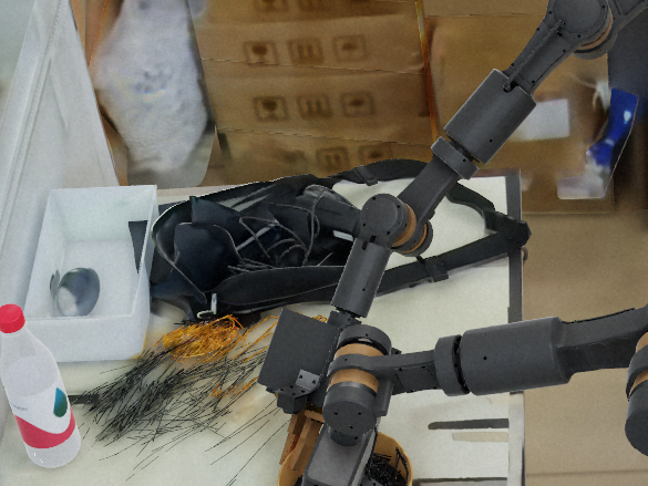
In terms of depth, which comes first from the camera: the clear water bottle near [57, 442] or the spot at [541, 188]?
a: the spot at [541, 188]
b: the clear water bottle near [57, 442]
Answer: b
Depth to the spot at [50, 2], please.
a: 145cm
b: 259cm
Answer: b
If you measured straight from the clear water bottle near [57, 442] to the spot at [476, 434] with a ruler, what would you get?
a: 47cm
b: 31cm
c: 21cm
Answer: a
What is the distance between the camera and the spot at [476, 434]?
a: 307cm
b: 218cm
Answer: b
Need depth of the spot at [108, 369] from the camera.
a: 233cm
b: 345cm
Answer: a
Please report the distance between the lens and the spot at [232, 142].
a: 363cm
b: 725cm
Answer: a
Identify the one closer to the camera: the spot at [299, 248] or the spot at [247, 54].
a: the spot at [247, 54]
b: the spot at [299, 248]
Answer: b
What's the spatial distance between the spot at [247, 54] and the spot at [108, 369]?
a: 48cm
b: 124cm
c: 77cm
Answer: b
